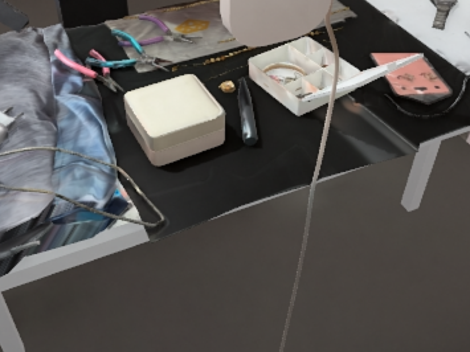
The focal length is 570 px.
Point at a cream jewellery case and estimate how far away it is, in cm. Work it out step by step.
Position in the image: (162, 119)
Opposite edges: (132, 132), (219, 103)
Span in pixels = √((219 − 132)² + (132 − 103)²) = 92 px
True span ≈ 11.2 cm
Depth = focal length × true span ÷ span in pixels = 570 × 11.2 ÷ 92 = 69.4 cm
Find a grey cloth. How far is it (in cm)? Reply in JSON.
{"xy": [195, 23], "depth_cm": 91.9}
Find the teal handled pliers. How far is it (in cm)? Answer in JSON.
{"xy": [144, 56], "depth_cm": 83.1}
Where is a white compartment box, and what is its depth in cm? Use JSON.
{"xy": [293, 53], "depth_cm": 82.2}
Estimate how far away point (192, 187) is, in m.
0.648
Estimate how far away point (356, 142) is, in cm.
70.9
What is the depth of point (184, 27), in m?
0.909
